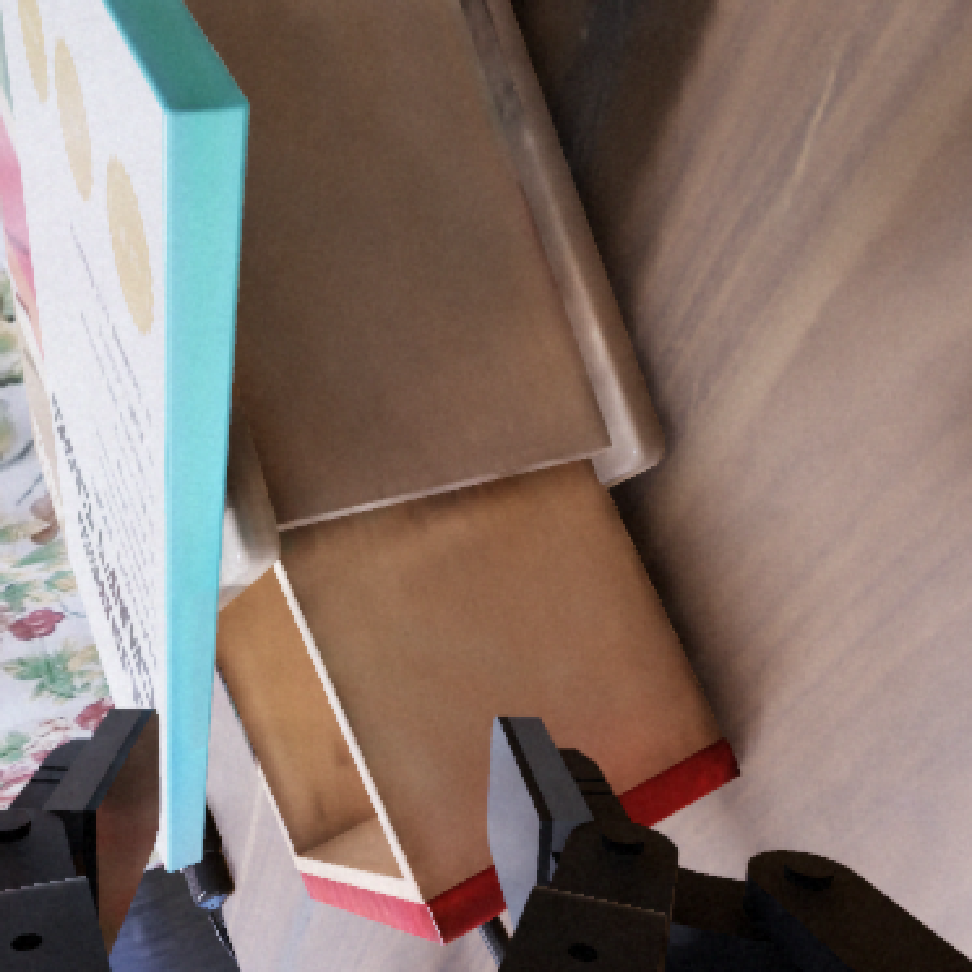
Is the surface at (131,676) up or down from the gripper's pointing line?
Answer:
down
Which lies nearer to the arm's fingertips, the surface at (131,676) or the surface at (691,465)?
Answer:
the surface at (691,465)
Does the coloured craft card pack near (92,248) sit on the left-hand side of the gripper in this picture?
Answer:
yes
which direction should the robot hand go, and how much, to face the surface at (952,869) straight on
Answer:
right 12.3 centimetres, down 3.6 centimetres
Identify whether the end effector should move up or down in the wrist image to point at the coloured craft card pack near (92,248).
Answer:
up
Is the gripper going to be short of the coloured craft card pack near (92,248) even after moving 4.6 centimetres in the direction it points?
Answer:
yes
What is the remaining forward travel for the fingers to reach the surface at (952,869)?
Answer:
3.8 centimetres
